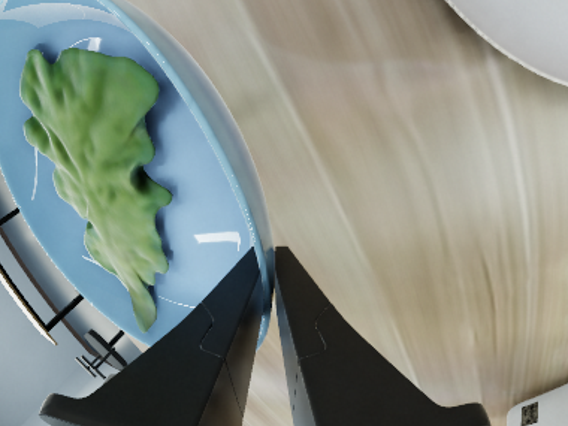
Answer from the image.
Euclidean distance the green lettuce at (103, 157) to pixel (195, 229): 5.1 centimeters.
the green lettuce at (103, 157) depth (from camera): 12.8 centimeters.
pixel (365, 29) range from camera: 18.0 centimeters.
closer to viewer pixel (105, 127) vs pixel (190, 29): Pixel (105, 127).
